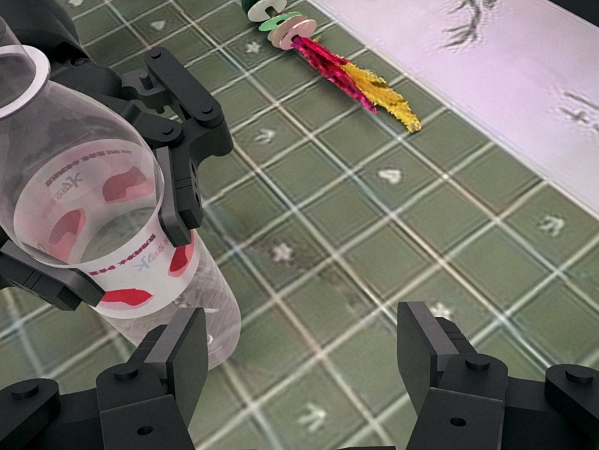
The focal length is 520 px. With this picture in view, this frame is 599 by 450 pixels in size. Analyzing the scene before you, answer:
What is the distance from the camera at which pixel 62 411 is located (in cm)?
10.5

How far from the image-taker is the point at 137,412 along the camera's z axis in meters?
0.086

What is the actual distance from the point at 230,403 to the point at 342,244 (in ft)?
0.407

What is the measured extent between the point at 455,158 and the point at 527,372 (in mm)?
157

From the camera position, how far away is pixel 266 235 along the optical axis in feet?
1.190

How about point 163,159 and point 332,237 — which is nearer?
point 163,159

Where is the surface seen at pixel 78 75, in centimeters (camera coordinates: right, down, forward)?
(-10.4, -7.0, 24.5)

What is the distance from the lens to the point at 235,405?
30.4 cm

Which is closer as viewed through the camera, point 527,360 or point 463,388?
point 463,388

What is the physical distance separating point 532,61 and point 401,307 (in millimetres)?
352

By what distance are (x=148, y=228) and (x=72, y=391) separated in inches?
7.16

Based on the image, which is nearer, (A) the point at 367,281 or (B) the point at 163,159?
(B) the point at 163,159

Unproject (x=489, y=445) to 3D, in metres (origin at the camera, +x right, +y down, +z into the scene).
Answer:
(0.027, 0.032, 0.075)

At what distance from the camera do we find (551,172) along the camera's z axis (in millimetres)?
362

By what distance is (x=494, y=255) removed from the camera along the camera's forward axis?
1.097ft

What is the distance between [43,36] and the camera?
0.237 meters

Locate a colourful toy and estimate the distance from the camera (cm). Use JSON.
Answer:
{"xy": [299, 26], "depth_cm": 43.0}

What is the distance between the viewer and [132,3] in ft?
1.722
